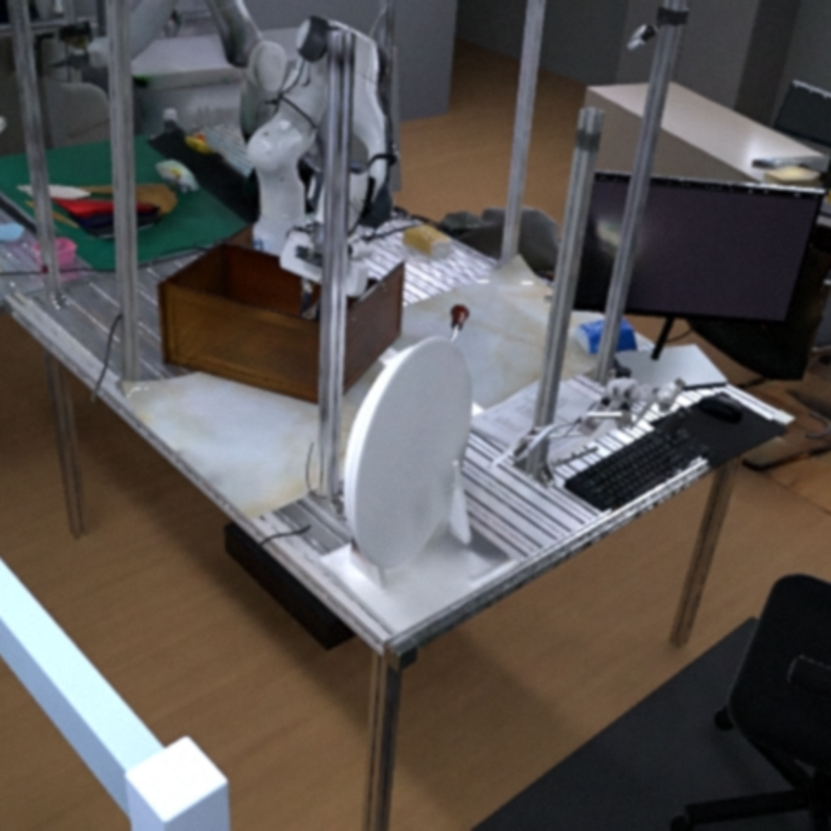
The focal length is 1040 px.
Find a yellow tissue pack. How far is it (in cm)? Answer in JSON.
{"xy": [418, 238], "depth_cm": 293.4}
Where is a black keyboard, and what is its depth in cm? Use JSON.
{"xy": [624, 466], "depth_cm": 213.7}
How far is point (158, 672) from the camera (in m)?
2.543
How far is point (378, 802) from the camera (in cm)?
201.7
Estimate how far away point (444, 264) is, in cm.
294.2
